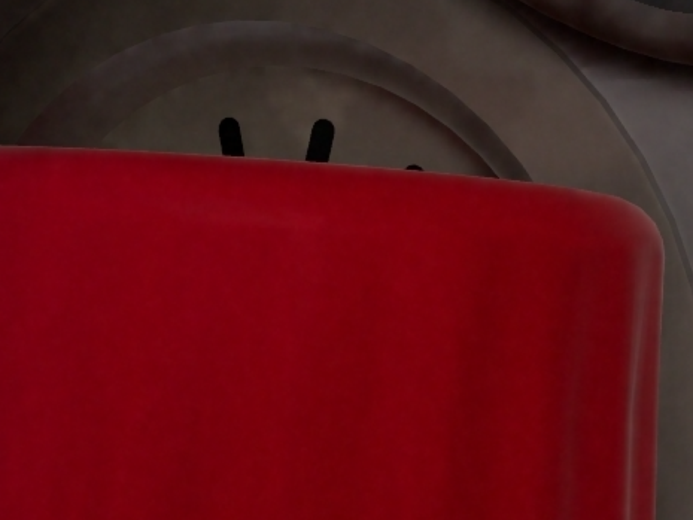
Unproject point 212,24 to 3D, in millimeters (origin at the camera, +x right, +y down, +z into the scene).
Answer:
(-17, -29, 154)

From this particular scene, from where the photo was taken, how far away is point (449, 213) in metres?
0.082

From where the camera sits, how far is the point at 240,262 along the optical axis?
7.9 cm

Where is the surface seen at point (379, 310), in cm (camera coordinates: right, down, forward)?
(0.2, 0.3, 8.0)

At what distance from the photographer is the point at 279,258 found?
79 mm

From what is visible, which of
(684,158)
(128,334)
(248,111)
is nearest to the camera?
(128,334)

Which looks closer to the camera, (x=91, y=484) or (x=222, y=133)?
(x=91, y=484)

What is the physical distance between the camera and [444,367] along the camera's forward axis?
3.21 inches

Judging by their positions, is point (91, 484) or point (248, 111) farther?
point (248, 111)

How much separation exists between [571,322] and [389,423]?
16 millimetres

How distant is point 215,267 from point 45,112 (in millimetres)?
94

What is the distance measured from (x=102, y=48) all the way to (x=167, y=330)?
9.0 cm

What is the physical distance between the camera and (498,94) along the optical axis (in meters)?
0.141

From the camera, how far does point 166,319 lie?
79mm

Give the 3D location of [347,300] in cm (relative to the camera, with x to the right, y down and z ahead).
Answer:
(0.0, 0.3, 8.0)

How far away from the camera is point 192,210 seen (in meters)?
0.079

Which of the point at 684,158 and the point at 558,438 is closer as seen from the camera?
the point at 558,438

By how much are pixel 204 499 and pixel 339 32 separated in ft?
0.265

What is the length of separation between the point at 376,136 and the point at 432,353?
0.078 m

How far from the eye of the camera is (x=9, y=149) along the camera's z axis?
8.6cm

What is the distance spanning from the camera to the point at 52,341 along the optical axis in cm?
8.0

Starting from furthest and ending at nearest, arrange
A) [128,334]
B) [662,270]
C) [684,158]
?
[684,158]
[662,270]
[128,334]

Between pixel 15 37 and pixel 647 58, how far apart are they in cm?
8.2
